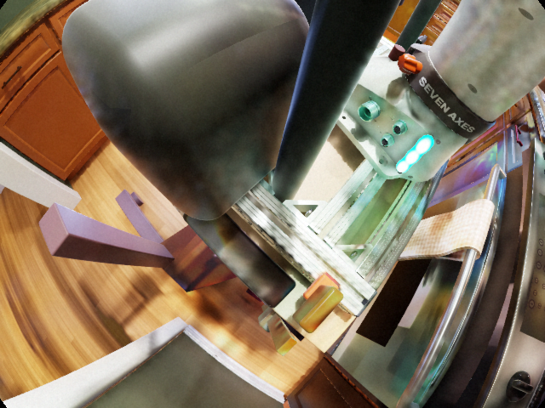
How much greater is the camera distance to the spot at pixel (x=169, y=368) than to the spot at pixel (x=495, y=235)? about 131 mm
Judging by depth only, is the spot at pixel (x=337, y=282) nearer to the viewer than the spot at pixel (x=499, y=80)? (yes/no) no
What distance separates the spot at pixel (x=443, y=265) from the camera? about 511 mm
